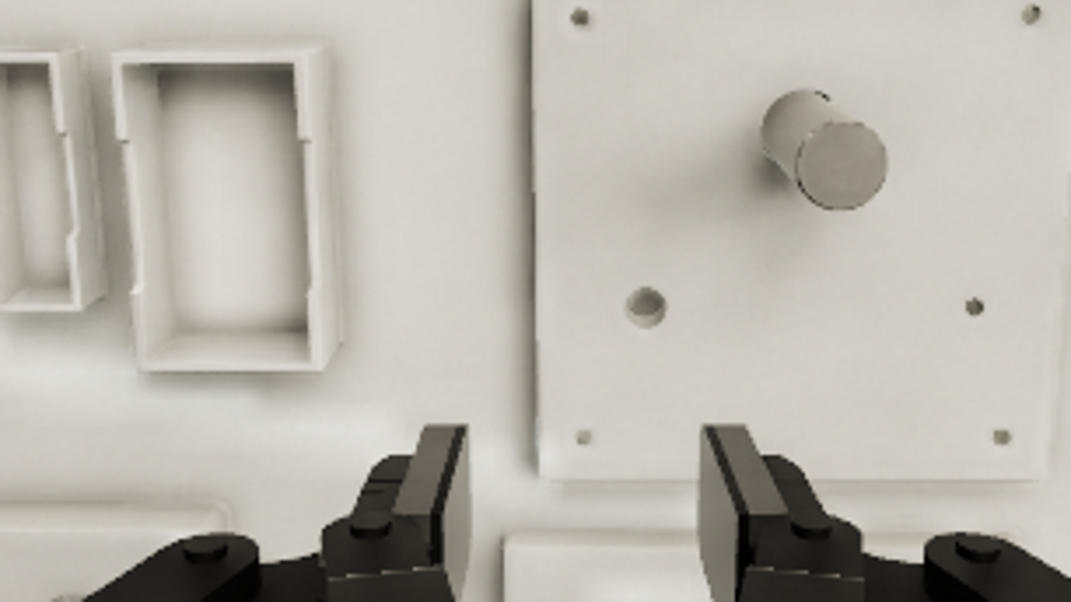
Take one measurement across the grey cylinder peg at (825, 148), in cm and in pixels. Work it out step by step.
Actual size ≈ 1.5 cm
Endpoints: (793, 181), (855, 119)
Size in the image = √((855 - 793)² + (181 - 119)²) = 88 px
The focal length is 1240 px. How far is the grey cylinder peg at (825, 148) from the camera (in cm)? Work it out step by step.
Distance = focal length · actual size / size in the image = 1240 · 1.5 / 88 = 21.1 cm
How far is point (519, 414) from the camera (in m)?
0.28
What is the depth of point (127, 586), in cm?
13.5
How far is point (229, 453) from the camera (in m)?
0.28
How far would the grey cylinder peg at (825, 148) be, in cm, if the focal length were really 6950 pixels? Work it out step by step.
Distance = focal length · actual size / size in the image = 6950 · 1.5 / 88 = 118.5 cm
